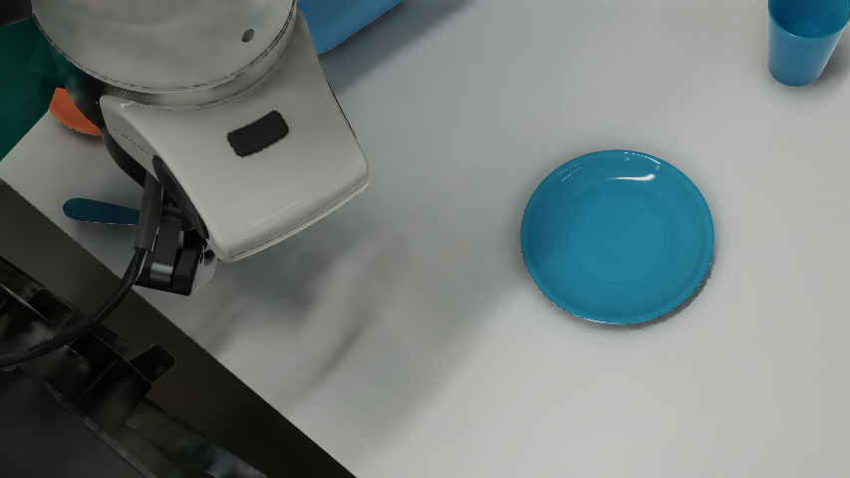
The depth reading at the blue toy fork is 58.9 cm.
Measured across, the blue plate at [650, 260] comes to 10.0 cm.
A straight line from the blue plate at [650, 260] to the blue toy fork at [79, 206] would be 31.3 cm long.
